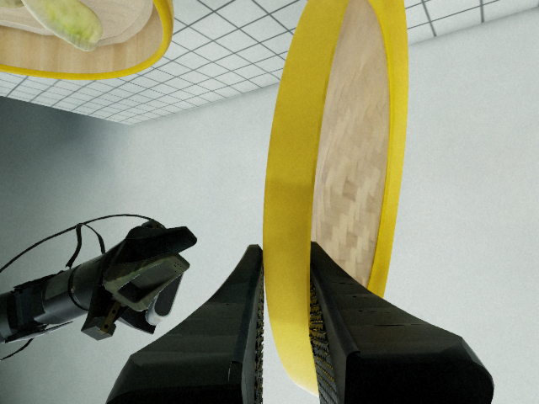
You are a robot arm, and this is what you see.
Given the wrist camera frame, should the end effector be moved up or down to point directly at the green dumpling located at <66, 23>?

Camera frame says up.

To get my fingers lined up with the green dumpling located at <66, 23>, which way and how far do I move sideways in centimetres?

It's 15.8 centimeters to the left.

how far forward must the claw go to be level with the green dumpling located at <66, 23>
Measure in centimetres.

Around 16.1 centimeters forward.

